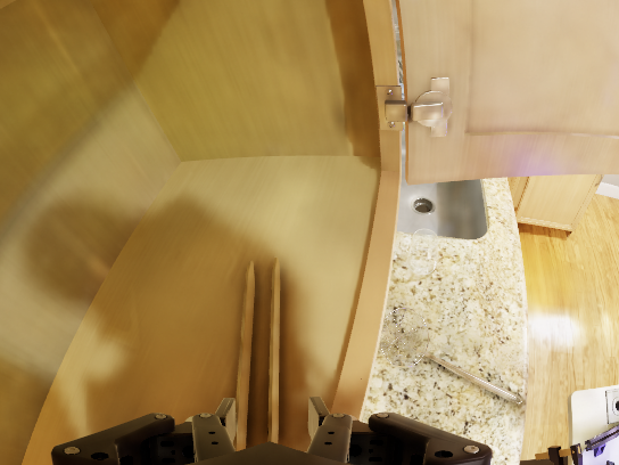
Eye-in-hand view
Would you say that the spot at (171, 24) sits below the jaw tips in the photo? no
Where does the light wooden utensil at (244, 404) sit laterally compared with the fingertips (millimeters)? left 19
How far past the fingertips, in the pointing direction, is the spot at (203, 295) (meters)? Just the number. 0.096
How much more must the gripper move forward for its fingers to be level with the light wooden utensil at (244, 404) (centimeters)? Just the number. 3.2
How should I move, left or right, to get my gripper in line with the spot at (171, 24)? left
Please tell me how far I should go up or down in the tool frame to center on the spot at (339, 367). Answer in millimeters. up 20
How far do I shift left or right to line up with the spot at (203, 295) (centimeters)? left 6.0
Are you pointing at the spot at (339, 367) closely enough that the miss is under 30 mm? no
